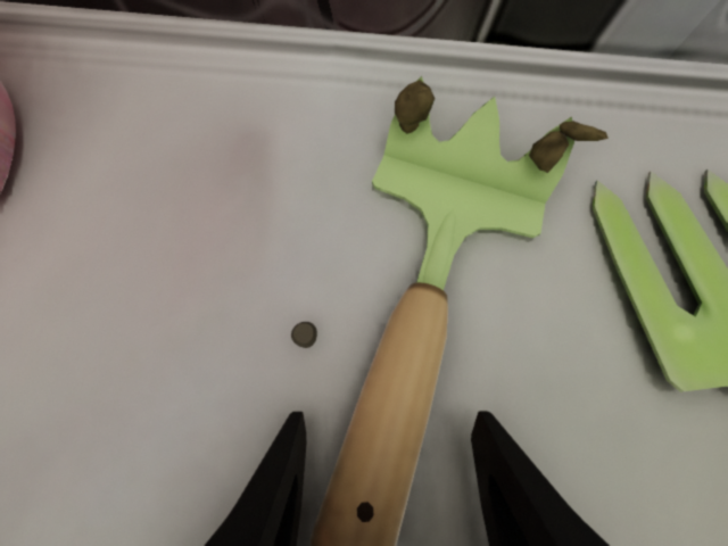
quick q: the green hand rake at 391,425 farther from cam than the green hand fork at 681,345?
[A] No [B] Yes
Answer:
[A]
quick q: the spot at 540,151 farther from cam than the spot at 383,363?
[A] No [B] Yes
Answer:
[B]
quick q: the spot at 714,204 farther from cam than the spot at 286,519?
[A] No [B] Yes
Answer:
[B]
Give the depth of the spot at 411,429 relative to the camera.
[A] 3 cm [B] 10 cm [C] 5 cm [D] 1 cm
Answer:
[B]
